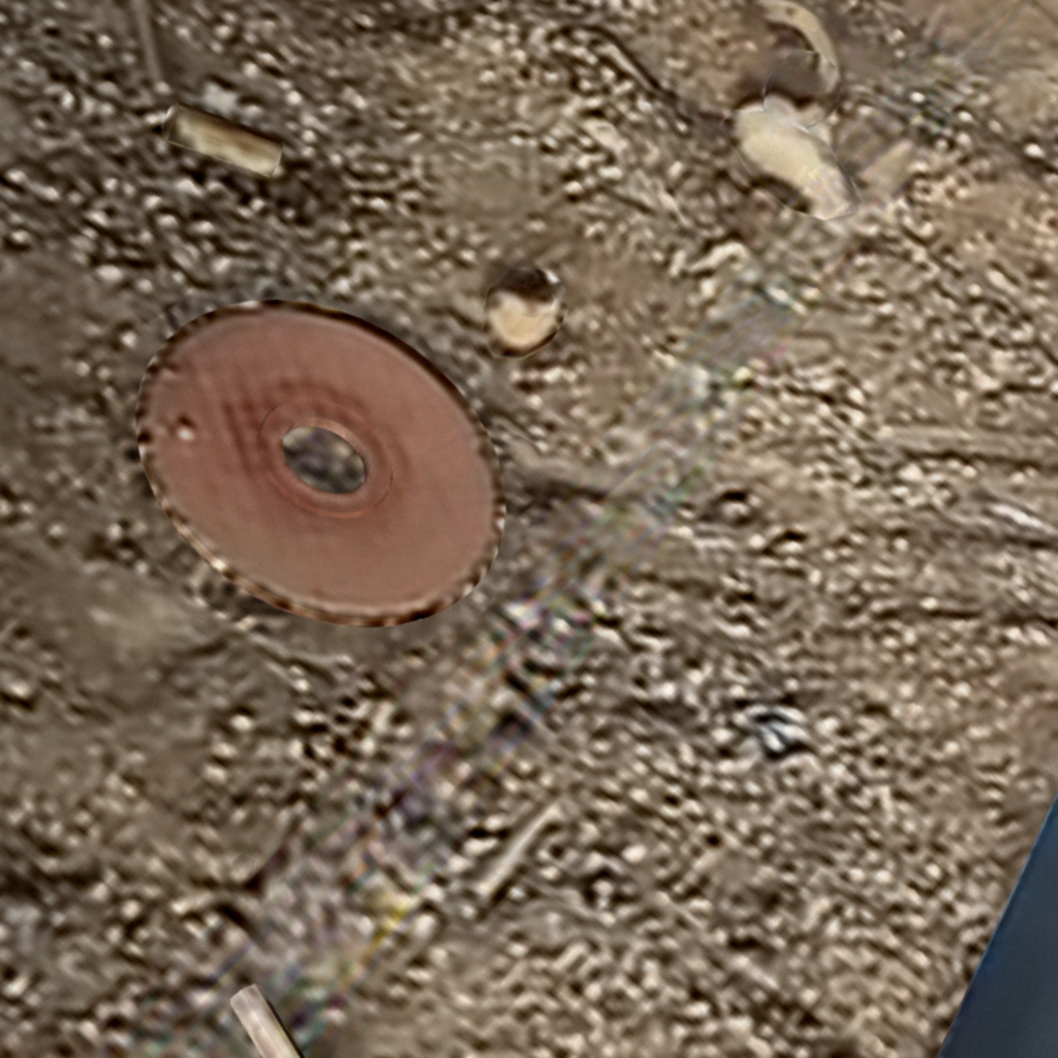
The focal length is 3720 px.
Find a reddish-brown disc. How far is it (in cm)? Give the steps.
Location: (312, 558)
Endpoints: (152, 358), (489, 569)
Apparent size = √((489 − 152)² + (569 − 358)²) = 398 px
Physical size ≈ 6.8 cm
Depth = focal length × physical size ÷ apparent size = 3720 × 6.8 ÷ 398 = 63.6 cm
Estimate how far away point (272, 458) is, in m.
0.632
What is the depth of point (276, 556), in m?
0.620
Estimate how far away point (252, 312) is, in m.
0.650
